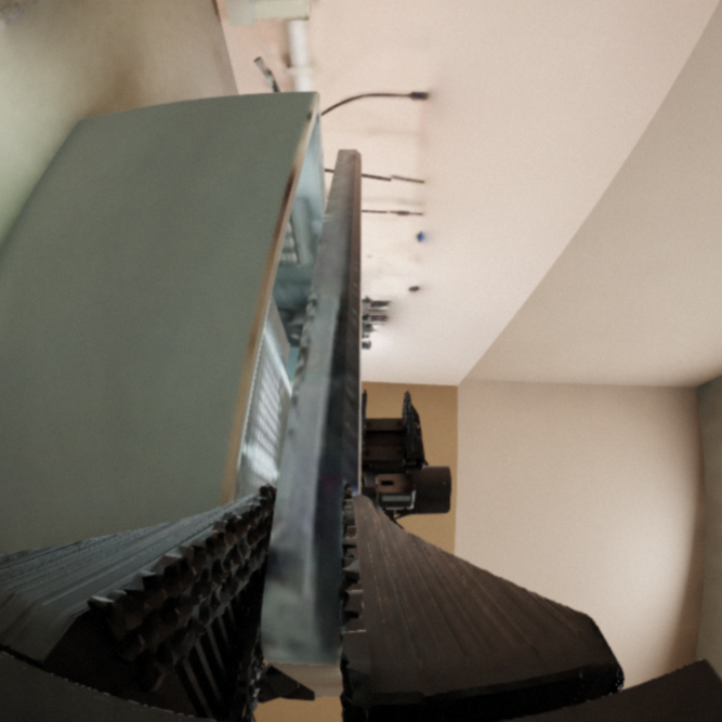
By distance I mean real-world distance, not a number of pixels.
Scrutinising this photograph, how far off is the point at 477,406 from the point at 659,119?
1434 millimetres

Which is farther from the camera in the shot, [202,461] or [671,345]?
[671,345]

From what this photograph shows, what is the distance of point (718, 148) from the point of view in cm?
49.0

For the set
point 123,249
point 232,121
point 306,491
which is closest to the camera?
point 306,491

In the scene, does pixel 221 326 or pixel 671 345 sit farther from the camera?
pixel 671 345

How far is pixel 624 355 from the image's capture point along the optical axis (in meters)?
1.449

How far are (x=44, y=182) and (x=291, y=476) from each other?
0.227 meters

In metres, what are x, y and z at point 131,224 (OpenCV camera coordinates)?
(-0.102, -0.060, 0.163)

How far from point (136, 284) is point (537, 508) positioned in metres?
1.841

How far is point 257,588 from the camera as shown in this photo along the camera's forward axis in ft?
0.251

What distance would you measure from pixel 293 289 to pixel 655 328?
133.4 cm

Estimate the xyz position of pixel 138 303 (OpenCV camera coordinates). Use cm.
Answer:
(-8.5, -2.2, 14.6)

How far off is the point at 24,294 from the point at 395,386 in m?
1.701

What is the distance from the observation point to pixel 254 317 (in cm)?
14.4

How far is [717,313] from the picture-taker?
1041 mm

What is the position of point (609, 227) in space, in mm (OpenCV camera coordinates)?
(527, -278, 763)

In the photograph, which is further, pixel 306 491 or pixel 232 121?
pixel 232 121

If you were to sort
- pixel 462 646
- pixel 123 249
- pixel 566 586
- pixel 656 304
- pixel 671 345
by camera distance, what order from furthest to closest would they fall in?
pixel 566 586 > pixel 671 345 > pixel 656 304 > pixel 123 249 > pixel 462 646

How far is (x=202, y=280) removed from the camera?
0.150 meters

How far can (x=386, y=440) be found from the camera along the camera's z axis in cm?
52.6

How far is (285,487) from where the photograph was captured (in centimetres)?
9.1

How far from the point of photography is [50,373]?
0.134 m

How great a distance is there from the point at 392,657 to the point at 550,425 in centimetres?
195.0
